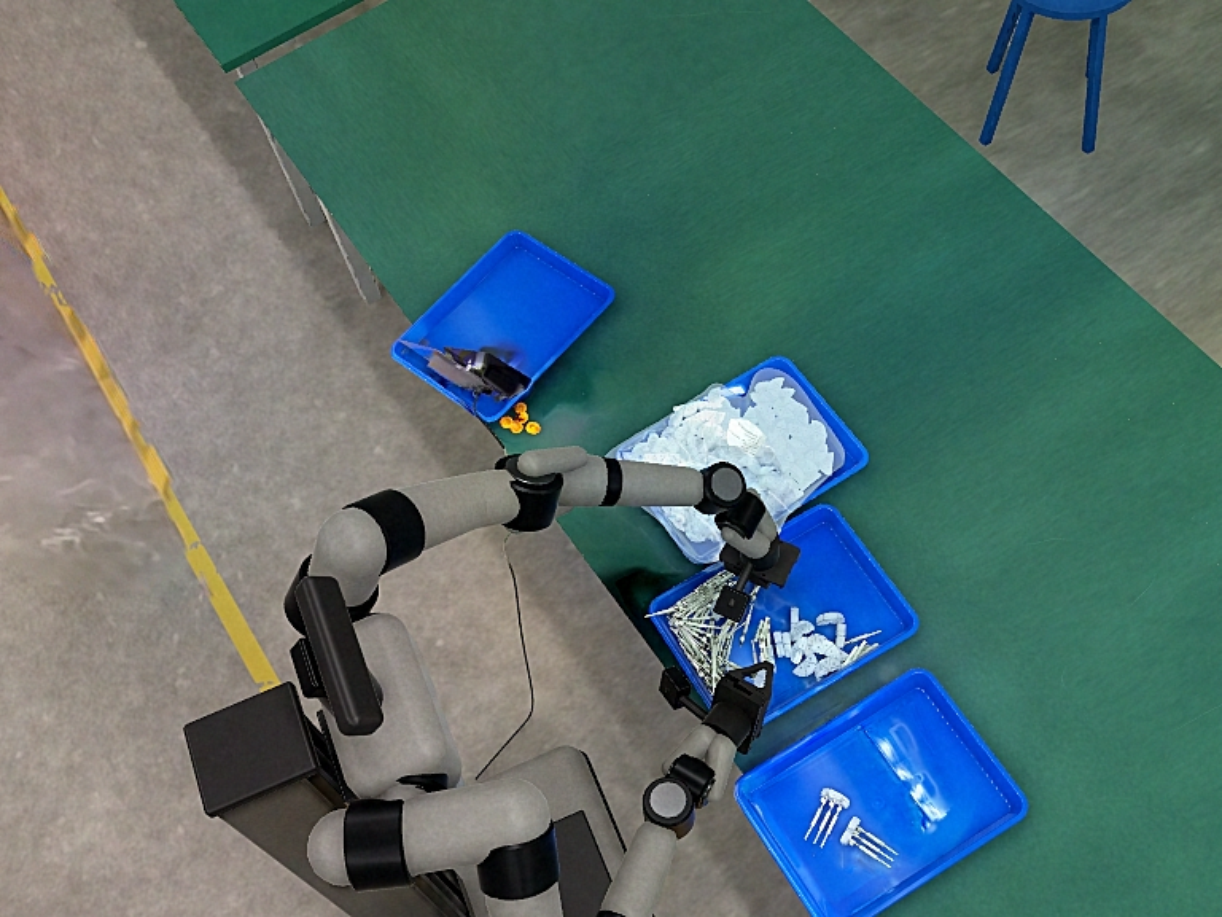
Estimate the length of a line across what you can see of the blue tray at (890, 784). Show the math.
Actual span ≈ 33.2 cm
Opposite edges: (778, 865), (978, 734)
Apparent span = √((978 − 778)² + (865 − 734)²) = 239 px
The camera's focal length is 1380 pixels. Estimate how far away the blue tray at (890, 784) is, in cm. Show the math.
Distance = focal length × actual span ÷ apparent span = 1380 × 33.2 ÷ 239 = 191.7 cm
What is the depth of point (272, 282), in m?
3.378
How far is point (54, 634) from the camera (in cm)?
296.3
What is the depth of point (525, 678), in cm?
279.8
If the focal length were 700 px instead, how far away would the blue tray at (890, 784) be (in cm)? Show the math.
Distance = focal length × actual span ÷ apparent span = 700 × 33.2 ÷ 239 = 97.2 cm
